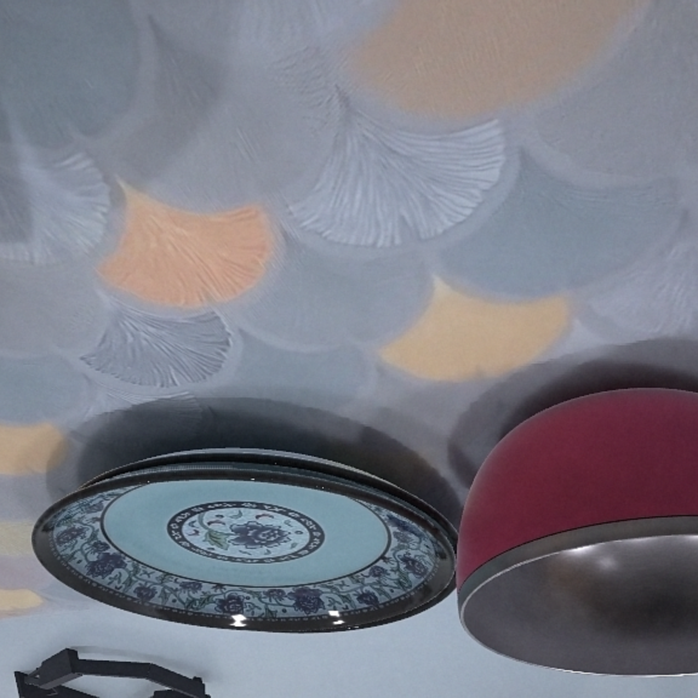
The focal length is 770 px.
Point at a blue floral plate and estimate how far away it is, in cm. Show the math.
Pixel: (295, 543)
Endpoints: (31, 533), (455, 559)
Size in the image = √((455 - 31)² + (559 - 533)²) = 425 px
Physical size ≈ 17.5 cm
Distance = focal length · physical size / size in the image = 770 · 17.5 / 425 = 31.7 cm
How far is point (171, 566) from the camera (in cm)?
38.0
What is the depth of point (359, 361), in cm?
26.1
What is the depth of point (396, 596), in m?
0.369
